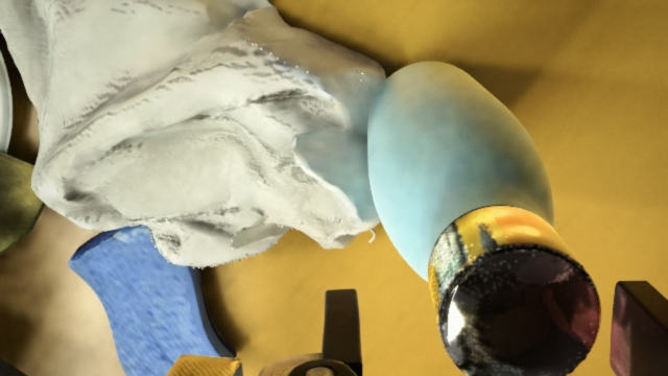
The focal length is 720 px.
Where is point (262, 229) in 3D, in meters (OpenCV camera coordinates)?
(-0.038, 0.022, 0.386)

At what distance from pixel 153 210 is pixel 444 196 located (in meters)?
0.222

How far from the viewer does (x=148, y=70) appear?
36.5cm

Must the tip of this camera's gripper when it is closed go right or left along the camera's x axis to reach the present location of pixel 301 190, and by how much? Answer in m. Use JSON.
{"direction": "left", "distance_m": 0.052}

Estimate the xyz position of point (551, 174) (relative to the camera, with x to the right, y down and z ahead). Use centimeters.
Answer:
(12.8, -0.8, 42.5)

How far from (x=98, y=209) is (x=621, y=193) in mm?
301

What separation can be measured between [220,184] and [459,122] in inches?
7.05

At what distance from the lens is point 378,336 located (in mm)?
458

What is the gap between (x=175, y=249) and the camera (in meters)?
0.400

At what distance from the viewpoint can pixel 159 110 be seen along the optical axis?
1.130 feet

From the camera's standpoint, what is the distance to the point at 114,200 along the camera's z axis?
0.388 metres

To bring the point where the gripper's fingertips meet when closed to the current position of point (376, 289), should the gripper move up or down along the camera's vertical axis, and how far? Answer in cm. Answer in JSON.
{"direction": "down", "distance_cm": 3.2}

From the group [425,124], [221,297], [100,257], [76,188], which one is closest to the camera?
[425,124]

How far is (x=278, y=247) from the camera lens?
444 mm

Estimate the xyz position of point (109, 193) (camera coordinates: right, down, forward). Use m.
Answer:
(-0.119, 0.003, 0.384)

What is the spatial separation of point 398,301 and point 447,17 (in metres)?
0.174

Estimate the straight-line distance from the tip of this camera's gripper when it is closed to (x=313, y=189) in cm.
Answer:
21.5

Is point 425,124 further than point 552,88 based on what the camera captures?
No

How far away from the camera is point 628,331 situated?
15.5cm

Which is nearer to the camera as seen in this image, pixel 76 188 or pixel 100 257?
pixel 76 188

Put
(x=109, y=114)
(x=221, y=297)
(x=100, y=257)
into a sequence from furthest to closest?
1. (x=221, y=297)
2. (x=100, y=257)
3. (x=109, y=114)

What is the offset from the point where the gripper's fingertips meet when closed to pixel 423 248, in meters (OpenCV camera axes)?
(-0.009, -0.013, 0.041)

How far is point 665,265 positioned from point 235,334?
0.268 metres

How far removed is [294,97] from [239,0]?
78mm

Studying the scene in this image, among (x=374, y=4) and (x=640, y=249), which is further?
(x=640, y=249)

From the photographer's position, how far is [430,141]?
240 millimetres

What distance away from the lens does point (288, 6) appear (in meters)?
0.405
